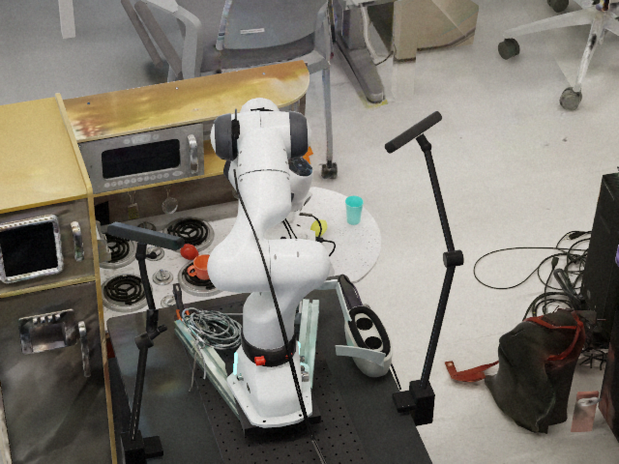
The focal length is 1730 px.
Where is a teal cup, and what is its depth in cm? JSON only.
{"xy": [353, 219], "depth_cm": 453.5}
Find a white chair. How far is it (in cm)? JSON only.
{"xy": [571, 97], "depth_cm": 582.7}
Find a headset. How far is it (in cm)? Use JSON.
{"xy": [362, 342], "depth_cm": 392.1}
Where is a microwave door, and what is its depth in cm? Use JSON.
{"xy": [108, 160], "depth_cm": 420.9}
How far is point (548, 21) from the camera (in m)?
6.001
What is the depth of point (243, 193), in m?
3.643
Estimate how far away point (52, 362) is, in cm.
426.7
